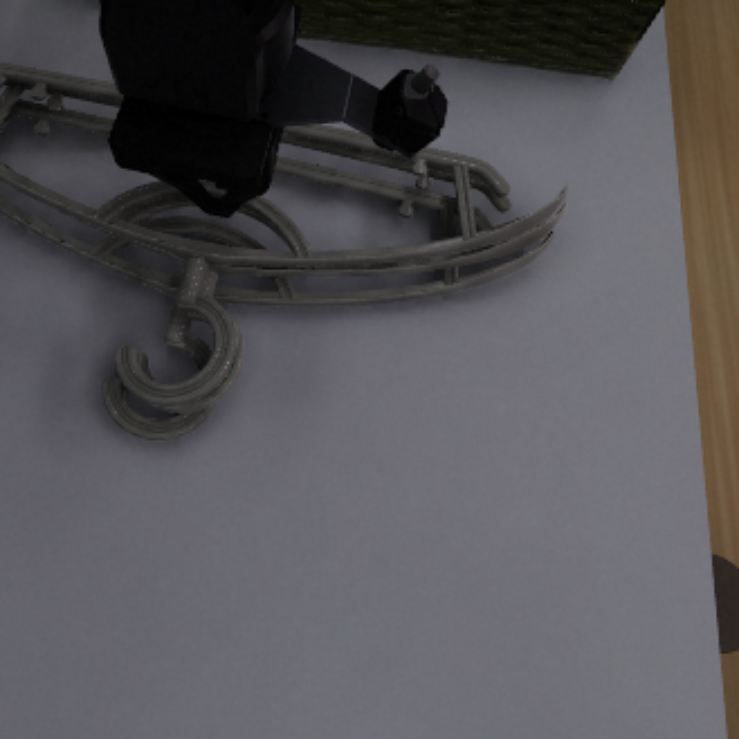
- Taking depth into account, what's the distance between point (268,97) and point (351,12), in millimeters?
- 212 millimeters
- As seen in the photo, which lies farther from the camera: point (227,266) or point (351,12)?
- point (351,12)
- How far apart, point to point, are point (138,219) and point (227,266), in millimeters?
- 61 millimeters
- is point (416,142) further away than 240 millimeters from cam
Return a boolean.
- true
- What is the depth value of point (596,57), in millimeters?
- 483 millimeters
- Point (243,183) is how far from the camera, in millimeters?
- 279 millimeters
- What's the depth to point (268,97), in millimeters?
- 285 millimeters
